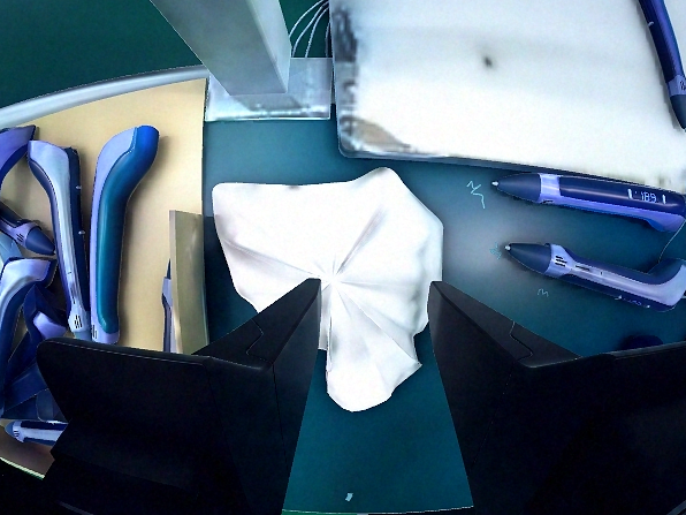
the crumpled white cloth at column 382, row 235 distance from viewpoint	8.1 inches
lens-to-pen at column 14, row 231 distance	8.6 inches
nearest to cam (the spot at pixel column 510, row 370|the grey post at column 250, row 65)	The spot at pixel column 510, row 370
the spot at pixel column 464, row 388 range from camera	3.1 inches
